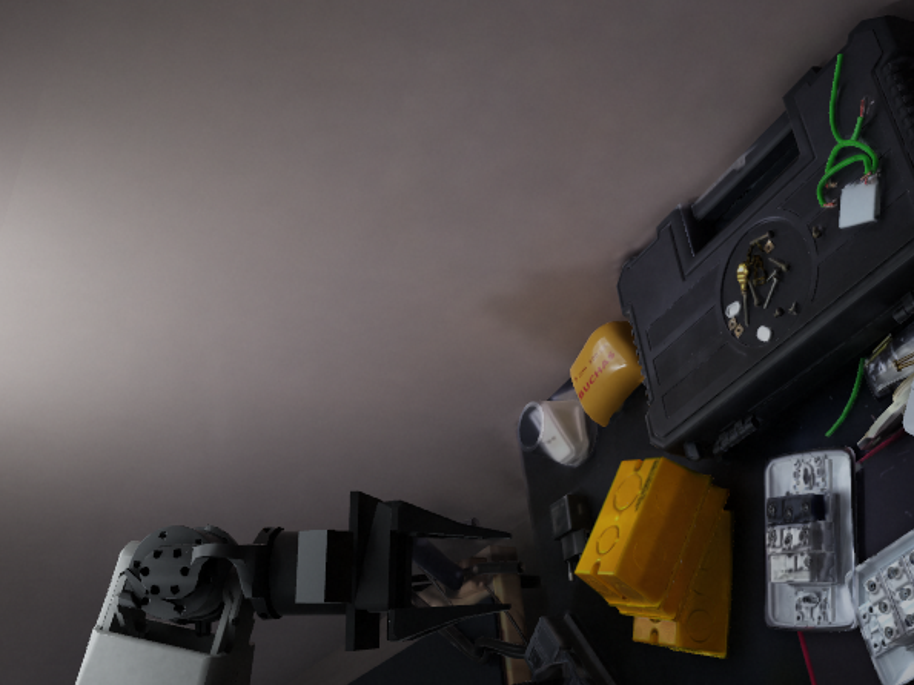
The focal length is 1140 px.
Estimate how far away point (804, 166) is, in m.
0.76
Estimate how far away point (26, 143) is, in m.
0.72
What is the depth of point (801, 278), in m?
0.75
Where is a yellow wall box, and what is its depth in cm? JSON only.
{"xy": [624, 573], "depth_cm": 80.7}
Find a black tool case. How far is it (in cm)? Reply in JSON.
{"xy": [668, 321], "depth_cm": 86.2}
